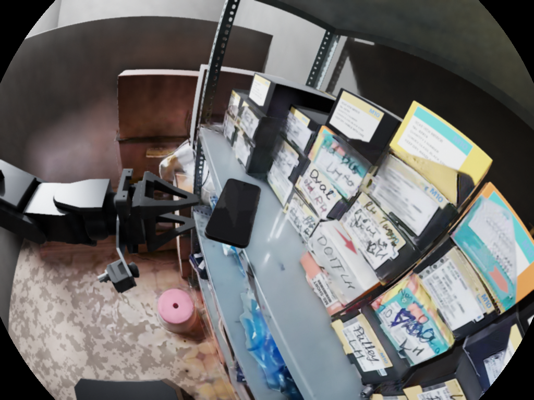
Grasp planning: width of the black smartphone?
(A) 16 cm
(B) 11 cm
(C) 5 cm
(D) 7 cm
(D) 7 cm
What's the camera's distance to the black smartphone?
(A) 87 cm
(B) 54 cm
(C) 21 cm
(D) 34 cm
(D) 34 cm
